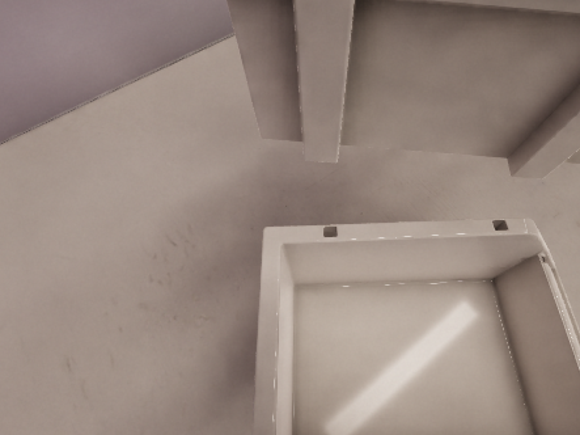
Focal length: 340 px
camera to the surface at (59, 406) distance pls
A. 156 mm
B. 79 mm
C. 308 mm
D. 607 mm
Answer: C
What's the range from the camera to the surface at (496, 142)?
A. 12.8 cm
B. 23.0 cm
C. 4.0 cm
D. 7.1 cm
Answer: A
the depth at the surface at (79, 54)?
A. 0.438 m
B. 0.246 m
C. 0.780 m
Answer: A
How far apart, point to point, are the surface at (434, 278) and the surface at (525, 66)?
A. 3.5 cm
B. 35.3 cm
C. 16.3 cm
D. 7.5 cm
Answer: C
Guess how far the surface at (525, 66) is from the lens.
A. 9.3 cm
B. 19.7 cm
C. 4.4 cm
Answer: A
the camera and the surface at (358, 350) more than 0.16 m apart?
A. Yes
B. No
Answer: A
